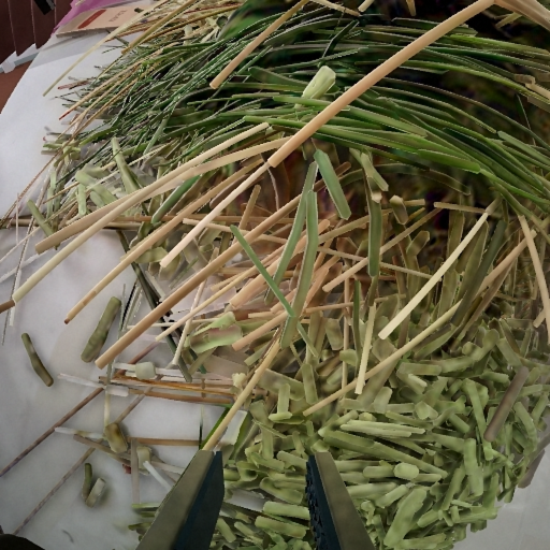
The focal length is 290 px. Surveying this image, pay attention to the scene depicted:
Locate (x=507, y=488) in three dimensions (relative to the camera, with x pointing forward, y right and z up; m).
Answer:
(0.106, 0.155, -0.142)

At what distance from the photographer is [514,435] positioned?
0.377ft

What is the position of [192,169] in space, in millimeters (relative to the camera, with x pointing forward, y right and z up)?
(78, -24, 31)

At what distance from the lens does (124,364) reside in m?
0.156

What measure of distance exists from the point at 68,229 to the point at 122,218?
113 mm

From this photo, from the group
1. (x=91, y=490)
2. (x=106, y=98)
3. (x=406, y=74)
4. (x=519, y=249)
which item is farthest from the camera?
(x=106, y=98)

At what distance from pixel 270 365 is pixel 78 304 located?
108 millimetres

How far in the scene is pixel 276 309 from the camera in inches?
5.81

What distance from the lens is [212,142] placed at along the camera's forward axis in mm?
130

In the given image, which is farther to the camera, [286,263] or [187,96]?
[187,96]

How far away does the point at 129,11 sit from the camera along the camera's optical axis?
23.7cm

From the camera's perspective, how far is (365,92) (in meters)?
0.104

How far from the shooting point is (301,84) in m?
0.116

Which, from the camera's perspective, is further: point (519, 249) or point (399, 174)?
point (399, 174)

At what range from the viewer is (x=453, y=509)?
0.097m

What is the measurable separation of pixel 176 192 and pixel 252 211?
0.159 feet

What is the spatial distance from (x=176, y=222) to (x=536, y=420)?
25.5 centimetres

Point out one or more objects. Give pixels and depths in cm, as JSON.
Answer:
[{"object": "thin brown stick", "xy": [141, 442], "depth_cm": 14.6}, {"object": "cut green plant stem", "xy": [510, 355], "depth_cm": 12.6}]
